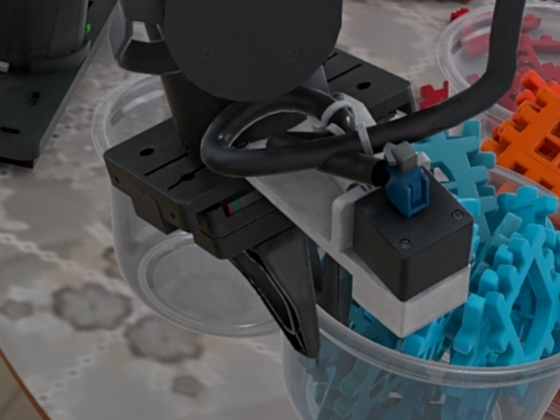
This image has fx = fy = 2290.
Comparing the point at <296, 82> and the point at <12, 103>, the more distant object is the point at <12, 103>.
Relative to the point at <298, 334>, the point at <85, 411> is further back by 13.7 cm.
The actual distance between the point at <298, 334> and the point at <296, 82> is close to 17.5 cm.
Along the camera's viewing axis, the point at <21, 264> is 109.6 cm out.
